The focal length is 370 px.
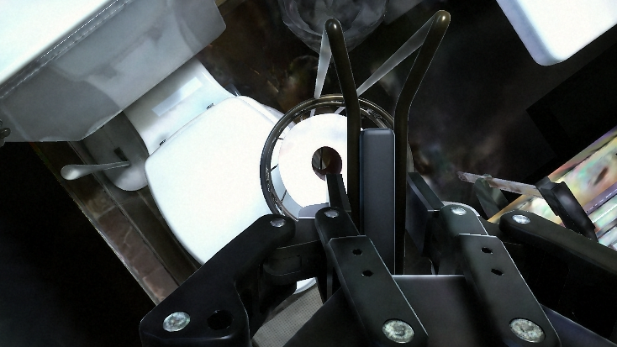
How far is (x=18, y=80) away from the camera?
1.378ft

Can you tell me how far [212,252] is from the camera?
2.630 ft

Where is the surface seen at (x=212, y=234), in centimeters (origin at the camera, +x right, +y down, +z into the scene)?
(-21.0, 13.4, 79.6)

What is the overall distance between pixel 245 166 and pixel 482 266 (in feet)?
2.340

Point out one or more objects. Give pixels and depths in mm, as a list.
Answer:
- toilet paper stand [375, 207]: 148 mm

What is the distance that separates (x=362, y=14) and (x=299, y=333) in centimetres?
101.5

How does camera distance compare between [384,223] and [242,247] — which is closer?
[242,247]

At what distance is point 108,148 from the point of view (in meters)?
1.032

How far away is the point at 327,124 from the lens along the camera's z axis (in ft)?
1.595

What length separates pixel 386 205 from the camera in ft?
0.487

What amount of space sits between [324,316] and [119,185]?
1.113 m

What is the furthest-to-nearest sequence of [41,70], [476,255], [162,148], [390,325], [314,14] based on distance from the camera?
[314,14] > [162,148] > [41,70] > [476,255] > [390,325]

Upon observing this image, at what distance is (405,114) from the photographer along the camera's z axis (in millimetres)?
151

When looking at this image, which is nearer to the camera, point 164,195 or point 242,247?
point 242,247

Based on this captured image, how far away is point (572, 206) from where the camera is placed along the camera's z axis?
41.5cm

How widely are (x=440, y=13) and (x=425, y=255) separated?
0.292ft

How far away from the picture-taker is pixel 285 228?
4.58 inches

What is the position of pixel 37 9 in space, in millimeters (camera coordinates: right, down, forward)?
(-290, -175, 388)
